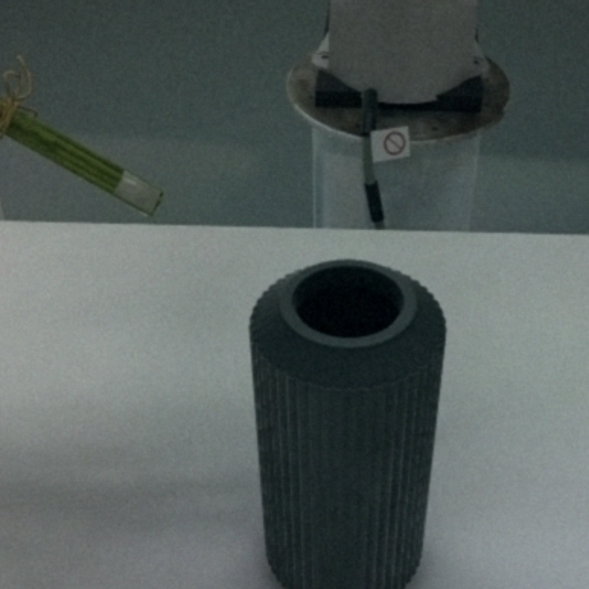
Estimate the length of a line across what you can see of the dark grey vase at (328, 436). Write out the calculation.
Physical size ~ 9.2 cm
Endpoints: (257, 442), (436, 428)
Size in pixels = sqrt((436 - 257)**2 + (442 - 428)**2) = 180 px
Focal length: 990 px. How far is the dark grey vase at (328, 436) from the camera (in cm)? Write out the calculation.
Depth = focal length * physical size / size in pixels = 990 * 9.2 / 180 = 50.6 cm
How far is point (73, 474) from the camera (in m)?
0.646
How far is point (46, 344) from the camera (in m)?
0.736
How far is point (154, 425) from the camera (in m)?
0.678
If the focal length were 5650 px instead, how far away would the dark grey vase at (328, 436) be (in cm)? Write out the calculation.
Depth = focal length * physical size / size in pixels = 5650 * 9.2 / 180 = 288.8 cm
